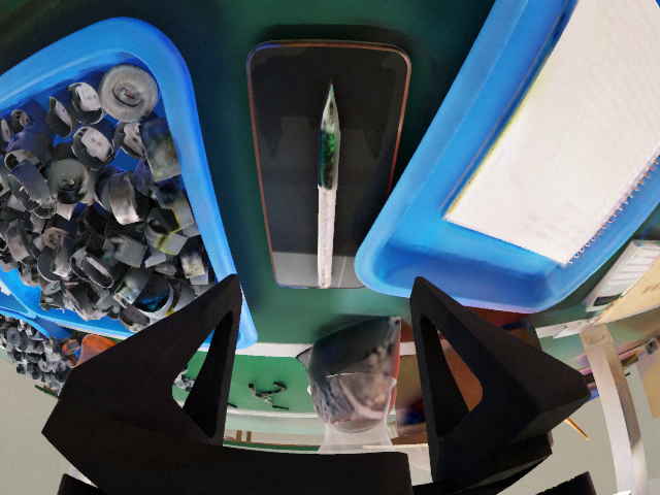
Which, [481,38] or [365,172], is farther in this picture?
[365,172]

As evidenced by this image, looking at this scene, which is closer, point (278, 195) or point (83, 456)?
point (83, 456)

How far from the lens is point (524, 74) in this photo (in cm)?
10.5

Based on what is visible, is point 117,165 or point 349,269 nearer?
point 117,165

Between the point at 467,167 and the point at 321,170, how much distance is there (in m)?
0.083

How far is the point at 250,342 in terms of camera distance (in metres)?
0.238

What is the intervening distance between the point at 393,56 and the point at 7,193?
25.6cm

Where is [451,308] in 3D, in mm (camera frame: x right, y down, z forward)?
(37, 19, 83)

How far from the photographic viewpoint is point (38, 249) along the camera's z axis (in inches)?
5.82

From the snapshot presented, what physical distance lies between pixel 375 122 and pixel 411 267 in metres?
0.106

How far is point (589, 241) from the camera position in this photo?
0.187 metres

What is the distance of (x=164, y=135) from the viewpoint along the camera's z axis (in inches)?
3.91

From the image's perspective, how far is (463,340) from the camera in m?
0.072

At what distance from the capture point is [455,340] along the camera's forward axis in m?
0.077

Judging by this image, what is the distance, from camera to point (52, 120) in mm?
102

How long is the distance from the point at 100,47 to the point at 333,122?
103 mm

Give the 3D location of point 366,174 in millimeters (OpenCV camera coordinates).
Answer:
(18, -37, 144)
